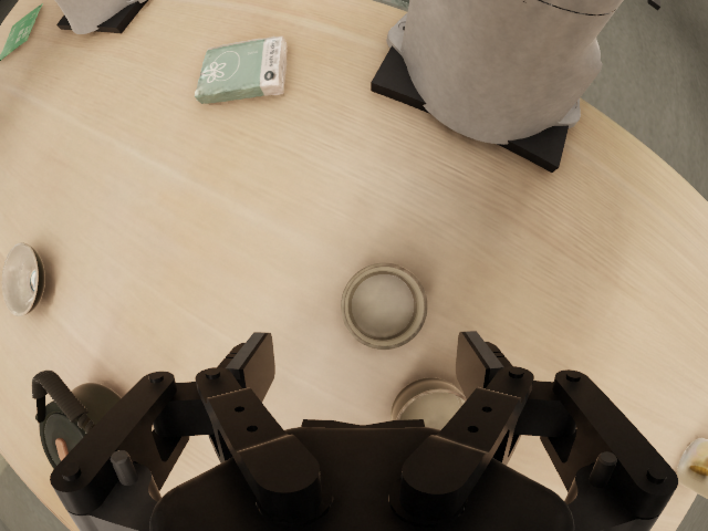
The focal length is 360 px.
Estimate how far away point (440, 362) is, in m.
0.257
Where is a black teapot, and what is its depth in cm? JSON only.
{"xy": [90, 406], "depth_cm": 21.6}
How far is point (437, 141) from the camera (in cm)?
27.4
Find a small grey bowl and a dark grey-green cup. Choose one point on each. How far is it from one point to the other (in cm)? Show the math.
Small grey bowl: at (29, 276), depth ≈ 27.5 cm
Dark grey-green cup: at (379, 306), depth ≈ 25.9 cm
Difference in the image plane ≈ 37.5 cm
Depth difference = 27.5 - 25.9 = 1.6 cm
Distance = √(difference in the image plane² + depth difference²) = √(37.5² + 1.6²) = 37.5 cm
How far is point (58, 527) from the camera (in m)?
0.910
